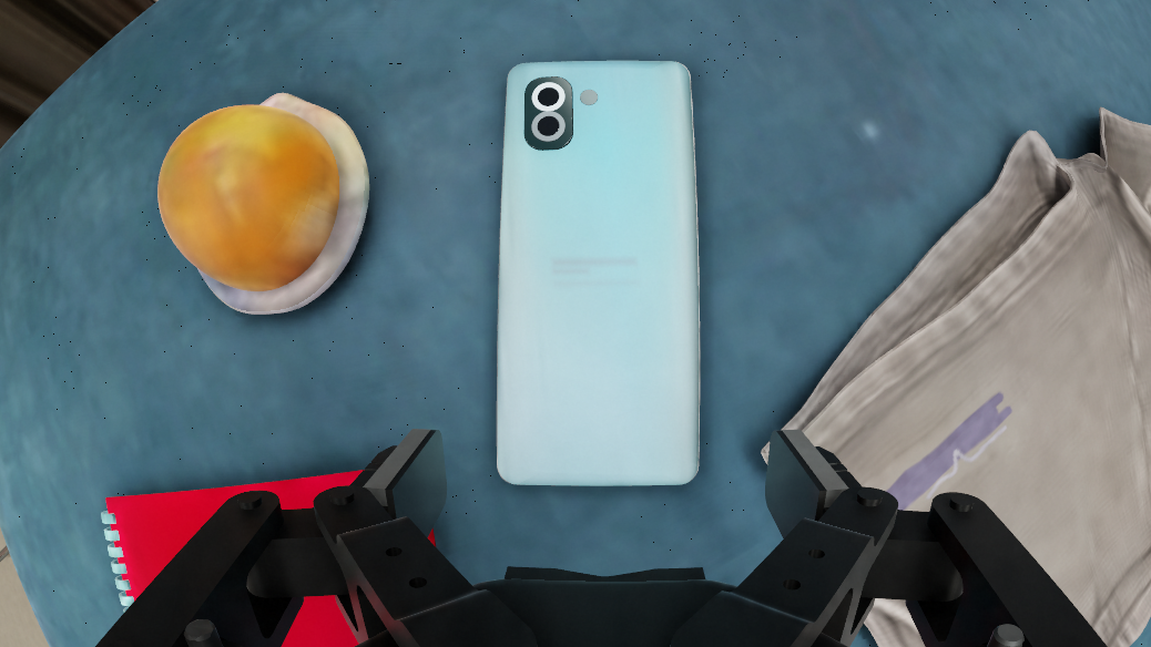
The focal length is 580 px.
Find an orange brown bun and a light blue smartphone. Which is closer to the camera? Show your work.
Orange brown bun: pixel (254, 216), depth ≈ 17.2 cm
Light blue smartphone: pixel (583, 198), depth ≈ 20.7 cm
Compare the depths: 17.2 < 20.7
Answer: orange brown bun
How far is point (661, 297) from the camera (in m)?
0.20
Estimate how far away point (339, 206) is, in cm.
20.2
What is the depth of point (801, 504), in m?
0.12
